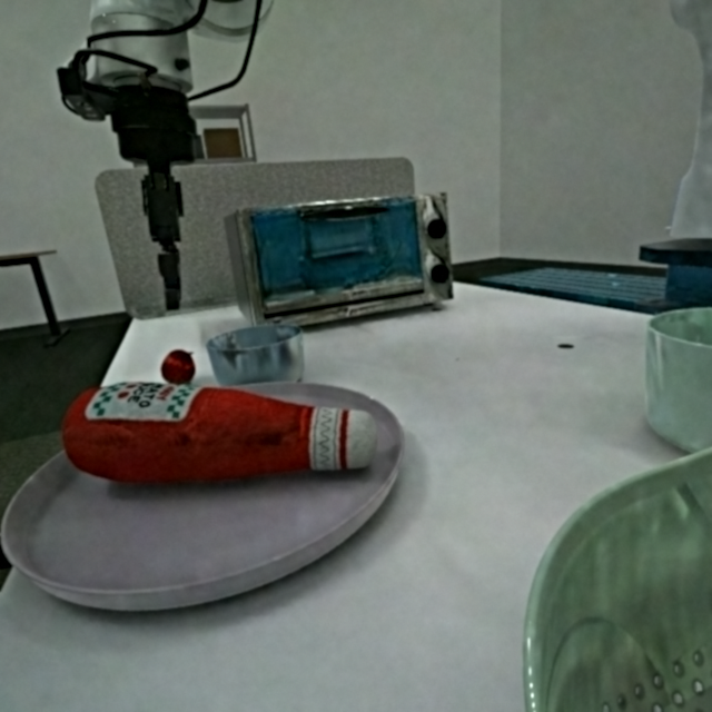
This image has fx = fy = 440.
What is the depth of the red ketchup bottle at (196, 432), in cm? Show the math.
True size ≈ 21.2 cm
Opposite edges: (62, 432), (377, 432)
Apparent size = 377 - 62 = 315 px
Distance from the camera = focal length × true size / apparent size = 440 × 21.2 / 315 = 29.6 cm
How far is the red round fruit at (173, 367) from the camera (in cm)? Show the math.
True size ≈ 4.0 cm
Opposite edges: (160, 367), (195, 367)
Apparent size = 195 - 160 = 35 px
Distance from the camera = focal length × true size / apparent size = 440 × 4.0 / 35 = 50.3 cm
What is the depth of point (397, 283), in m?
0.79
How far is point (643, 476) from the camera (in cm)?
13.1
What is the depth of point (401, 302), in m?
0.81
